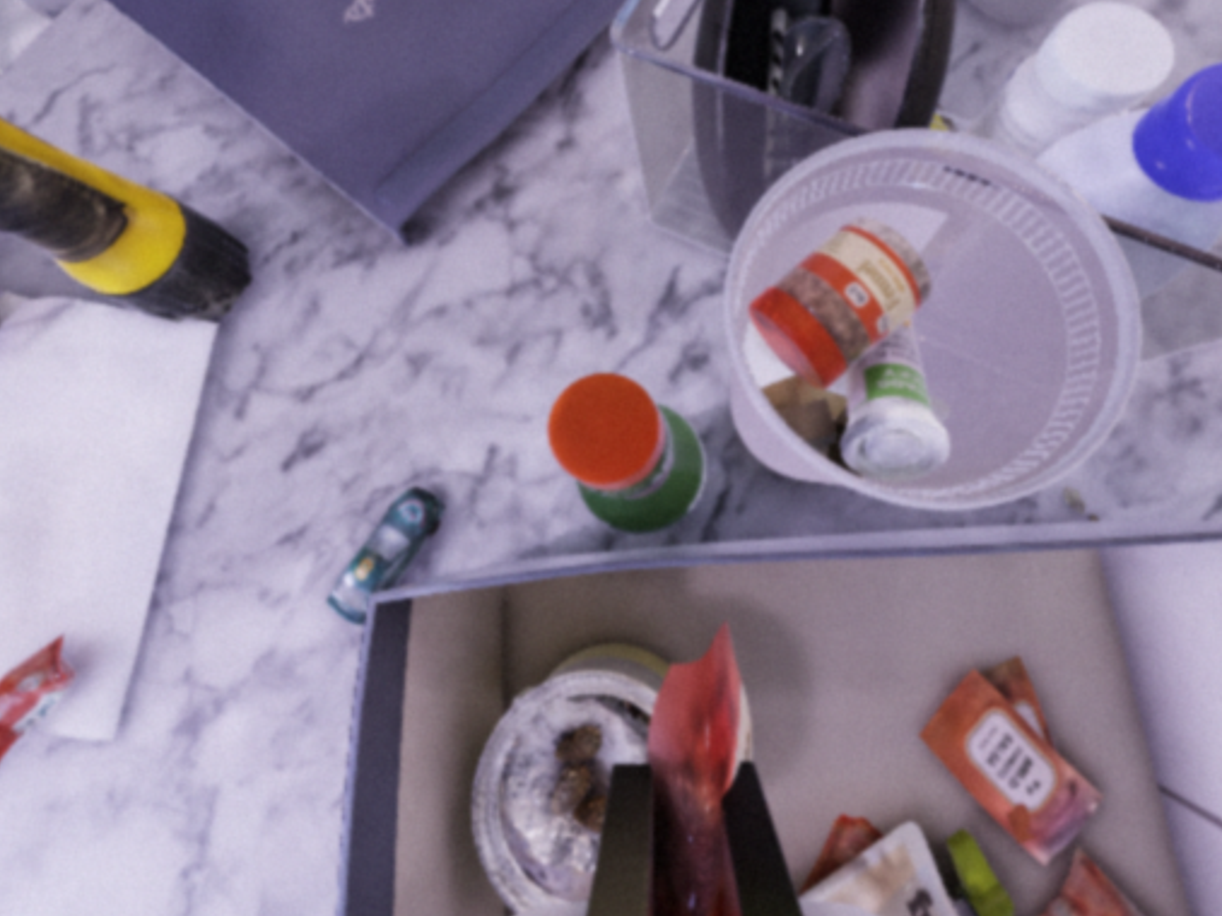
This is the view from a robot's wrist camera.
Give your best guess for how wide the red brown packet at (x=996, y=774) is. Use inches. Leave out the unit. 1.6
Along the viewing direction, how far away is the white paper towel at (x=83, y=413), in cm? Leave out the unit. 29.6
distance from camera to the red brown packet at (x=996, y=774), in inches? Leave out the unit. 8.9
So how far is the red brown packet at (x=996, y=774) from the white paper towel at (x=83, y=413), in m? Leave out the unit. 0.514
